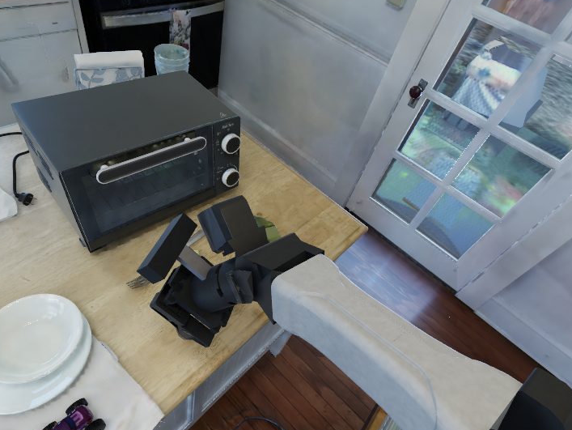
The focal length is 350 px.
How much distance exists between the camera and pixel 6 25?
1412mm

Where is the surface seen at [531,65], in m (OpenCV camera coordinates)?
(0.908, -0.554, 1.326)

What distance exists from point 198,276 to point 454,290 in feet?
6.289

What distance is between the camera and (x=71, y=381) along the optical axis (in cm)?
50.3

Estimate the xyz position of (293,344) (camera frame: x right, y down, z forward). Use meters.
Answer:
(0.032, 0.594, 1.585)

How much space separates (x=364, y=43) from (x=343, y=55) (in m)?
0.129

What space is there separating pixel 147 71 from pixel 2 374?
183.7cm

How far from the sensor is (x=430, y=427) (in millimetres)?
210

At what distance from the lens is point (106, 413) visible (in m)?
0.501

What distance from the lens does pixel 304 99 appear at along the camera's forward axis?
2.086m

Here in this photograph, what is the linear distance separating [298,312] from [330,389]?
1382 millimetres

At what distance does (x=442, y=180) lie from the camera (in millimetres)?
1748

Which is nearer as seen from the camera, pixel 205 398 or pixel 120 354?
pixel 120 354

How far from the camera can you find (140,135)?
24.46 inches

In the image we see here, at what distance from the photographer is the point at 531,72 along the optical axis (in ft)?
4.368

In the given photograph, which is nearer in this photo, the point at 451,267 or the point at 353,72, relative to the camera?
the point at 353,72

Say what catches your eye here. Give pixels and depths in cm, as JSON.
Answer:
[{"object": "toy monster truck", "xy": [73, 426], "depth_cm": 44.9}, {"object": "black toaster oven", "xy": [154, 154], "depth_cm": 58.7}, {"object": "white bowl", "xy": [6, 351], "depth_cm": 51.2}, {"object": "light blue cup", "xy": [176, 51], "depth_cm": 97.9}, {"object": "power cord", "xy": [27, 201], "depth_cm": 70.6}]

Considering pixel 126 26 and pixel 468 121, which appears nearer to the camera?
pixel 468 121
